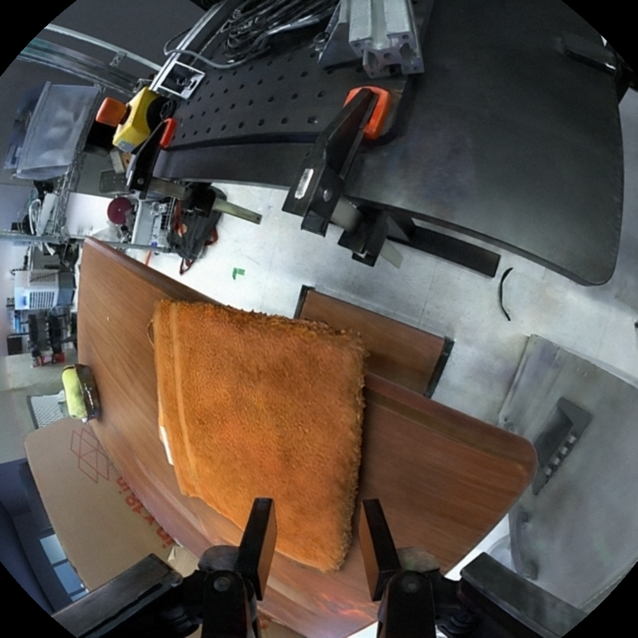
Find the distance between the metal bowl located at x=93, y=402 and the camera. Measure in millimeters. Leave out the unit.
308

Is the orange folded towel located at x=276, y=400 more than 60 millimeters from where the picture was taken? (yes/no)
yes

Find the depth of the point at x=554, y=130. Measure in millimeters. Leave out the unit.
98

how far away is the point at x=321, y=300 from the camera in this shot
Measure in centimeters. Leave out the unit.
91.5

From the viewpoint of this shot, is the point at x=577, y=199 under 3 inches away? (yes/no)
no

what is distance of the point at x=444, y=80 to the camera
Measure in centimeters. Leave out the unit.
12.6

